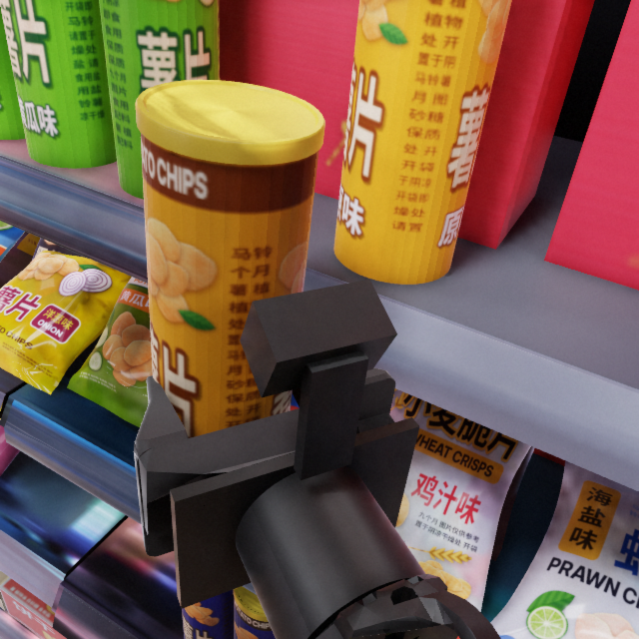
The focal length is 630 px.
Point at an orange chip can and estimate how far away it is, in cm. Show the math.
Pixel: (429, 113)
Endpoints: (346, 130), (479, 144)
Size in pixels = sqrt((479 - 346)^2 + (144 - 130)^2) = 134 px
Real size ≈ 6.9 cm
Depth = focal length * real size / size in pixels = 630 * 6.9 / 134 = 32.4 cm
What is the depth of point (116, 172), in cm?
44.9
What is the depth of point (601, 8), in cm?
53.9
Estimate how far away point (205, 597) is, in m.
0.25
